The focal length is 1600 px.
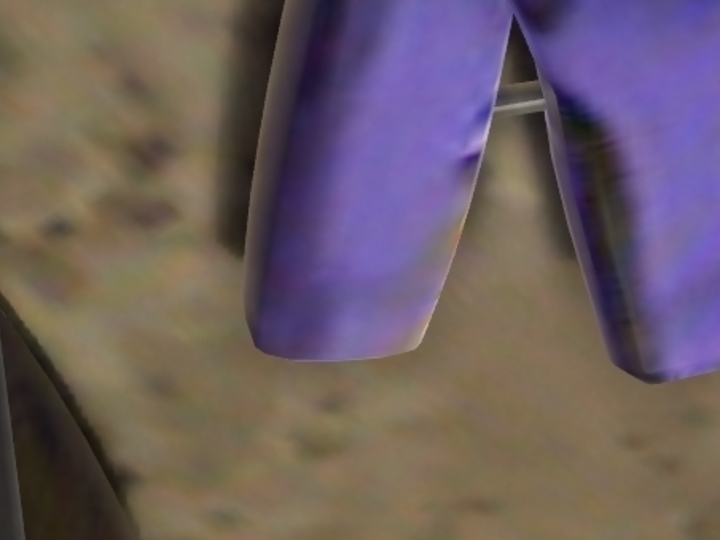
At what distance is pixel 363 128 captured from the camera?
0.348 ft

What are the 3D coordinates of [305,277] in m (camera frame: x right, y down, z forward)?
(-0.004, 0.001, 0.114)

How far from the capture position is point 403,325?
4.74 inches

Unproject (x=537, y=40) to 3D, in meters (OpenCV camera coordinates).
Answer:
(0.011, -0.015, 0.101)

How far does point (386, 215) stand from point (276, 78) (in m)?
0.012

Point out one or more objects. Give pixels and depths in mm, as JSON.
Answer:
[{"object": "purple clip", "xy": [371, 94], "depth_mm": 105}]

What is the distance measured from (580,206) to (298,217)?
2.0cm

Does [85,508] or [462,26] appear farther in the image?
[85,508]

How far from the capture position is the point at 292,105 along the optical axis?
0.348 feet

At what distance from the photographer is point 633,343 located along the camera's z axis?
0.378 ft

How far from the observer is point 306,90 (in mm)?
104

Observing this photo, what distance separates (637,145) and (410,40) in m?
0.018

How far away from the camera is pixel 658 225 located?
0.369ft

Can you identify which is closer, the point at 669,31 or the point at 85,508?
the point at 669,31

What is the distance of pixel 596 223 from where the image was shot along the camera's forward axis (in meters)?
0.111

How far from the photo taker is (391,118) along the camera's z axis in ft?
0.348
